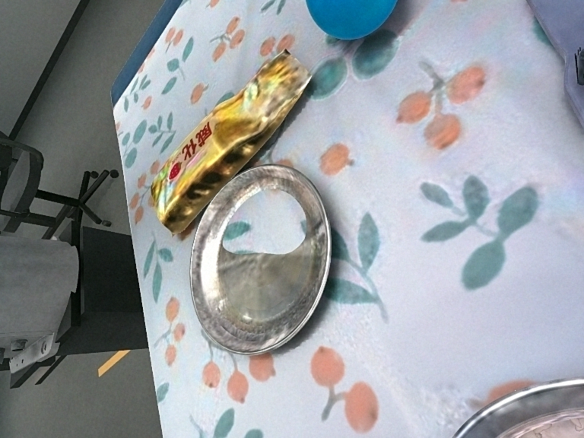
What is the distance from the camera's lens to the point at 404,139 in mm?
192

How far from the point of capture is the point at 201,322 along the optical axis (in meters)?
0.241

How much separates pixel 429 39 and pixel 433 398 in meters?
0.205

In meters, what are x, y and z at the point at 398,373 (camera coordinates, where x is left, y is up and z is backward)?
(-0.055, -0.080, -0.164)

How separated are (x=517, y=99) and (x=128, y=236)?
54.4 centimetres

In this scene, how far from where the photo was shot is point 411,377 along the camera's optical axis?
159mm

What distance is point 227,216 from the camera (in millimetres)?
272

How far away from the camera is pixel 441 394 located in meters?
0.150

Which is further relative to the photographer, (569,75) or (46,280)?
(46,280)

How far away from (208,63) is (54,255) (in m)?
0.328

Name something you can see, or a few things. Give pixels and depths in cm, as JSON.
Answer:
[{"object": "steel plate", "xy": [254, 299], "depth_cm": 23.4}, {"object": "gold snack package", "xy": [172, 202], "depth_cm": 27.7}]

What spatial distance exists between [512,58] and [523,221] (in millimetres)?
89

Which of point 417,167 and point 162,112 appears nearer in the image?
point 417,167

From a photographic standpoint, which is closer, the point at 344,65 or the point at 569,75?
the point at 569,75

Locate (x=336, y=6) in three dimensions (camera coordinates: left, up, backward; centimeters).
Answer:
(-2.7, 12.9, -19.2)

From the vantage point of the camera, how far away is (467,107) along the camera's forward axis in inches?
6.87

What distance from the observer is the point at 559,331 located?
131 millimetres

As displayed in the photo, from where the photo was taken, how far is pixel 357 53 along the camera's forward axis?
23.1cm
